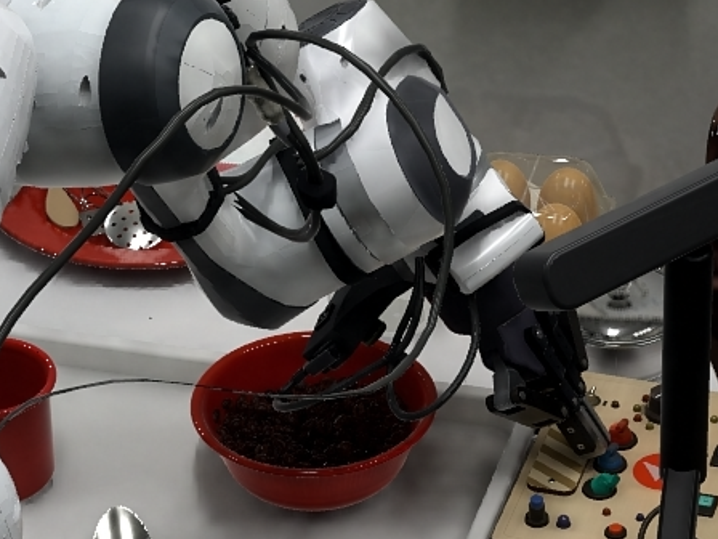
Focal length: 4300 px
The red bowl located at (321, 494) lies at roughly 2.8 meters from the camera.
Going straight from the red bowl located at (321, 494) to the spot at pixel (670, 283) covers 0.7 meters.
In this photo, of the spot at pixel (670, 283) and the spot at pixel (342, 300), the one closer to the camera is the spot at pixel (670, 283).
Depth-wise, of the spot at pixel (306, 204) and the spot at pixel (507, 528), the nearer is the spot at pixel (306, 204).
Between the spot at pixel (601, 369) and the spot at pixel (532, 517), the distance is 0.2 meters.
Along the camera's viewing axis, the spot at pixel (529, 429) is 2.8 meters out.
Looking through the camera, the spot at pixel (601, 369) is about 2.9 meters away.
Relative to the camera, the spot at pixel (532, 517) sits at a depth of 2.8 meters.
